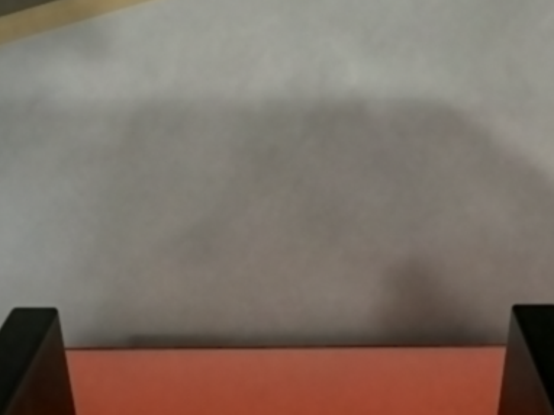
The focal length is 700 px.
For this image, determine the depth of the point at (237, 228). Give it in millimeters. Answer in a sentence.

Looking through the camera, the point at (237, 228) is about 233 mm away.

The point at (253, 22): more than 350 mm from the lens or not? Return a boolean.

False

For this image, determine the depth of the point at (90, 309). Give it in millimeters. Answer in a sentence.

The z-distance from the camera to the point at (90, 309) is 234 mm.

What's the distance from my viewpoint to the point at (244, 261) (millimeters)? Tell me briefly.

The point at (244, 261) is at a depth of 232 mm.

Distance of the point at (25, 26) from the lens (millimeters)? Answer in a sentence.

From the viewpoint of this photo, the point at (25, 26) is 239 mm away.

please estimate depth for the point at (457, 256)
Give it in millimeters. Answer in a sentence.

From where the picture was taken, the point at (457, 256) is about 229 mm away.

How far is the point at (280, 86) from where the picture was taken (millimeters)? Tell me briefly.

The depth at the point at (280, 86) is 234 mm.

